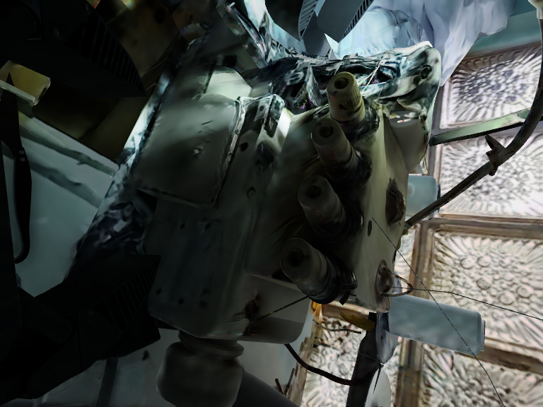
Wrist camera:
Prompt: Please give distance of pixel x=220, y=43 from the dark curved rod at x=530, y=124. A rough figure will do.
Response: 0.21 m.

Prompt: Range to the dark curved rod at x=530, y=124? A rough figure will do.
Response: 0.17 m.

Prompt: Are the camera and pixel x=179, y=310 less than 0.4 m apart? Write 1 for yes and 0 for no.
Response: 1

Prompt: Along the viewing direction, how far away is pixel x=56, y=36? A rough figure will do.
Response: 0.10 m.

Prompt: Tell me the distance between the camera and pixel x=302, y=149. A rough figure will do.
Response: 0.19 m.

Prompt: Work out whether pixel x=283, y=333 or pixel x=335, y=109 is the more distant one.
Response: Pixel x=283, y=333.

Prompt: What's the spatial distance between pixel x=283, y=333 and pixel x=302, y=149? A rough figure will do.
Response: 0.14 m.

